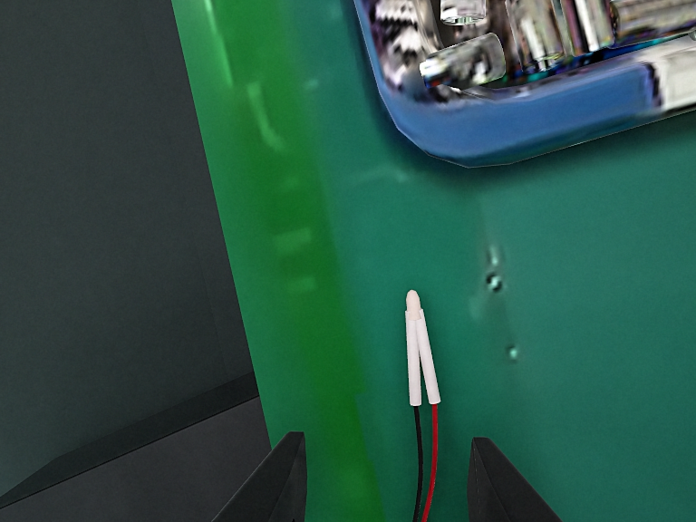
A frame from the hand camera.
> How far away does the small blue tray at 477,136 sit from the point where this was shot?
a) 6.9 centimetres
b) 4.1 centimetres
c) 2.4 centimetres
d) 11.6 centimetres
d) 11.6 centimetres
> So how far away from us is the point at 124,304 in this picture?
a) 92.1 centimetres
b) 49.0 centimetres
a) 92.1 centimetres
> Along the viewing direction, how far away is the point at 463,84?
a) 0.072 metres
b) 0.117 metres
b) 0.117 metres
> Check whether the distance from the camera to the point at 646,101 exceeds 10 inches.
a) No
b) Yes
a) No
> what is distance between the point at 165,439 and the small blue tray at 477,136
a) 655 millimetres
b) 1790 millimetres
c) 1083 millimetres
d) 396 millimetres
a) 655 millimetres
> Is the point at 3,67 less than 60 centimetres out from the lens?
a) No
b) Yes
a) No
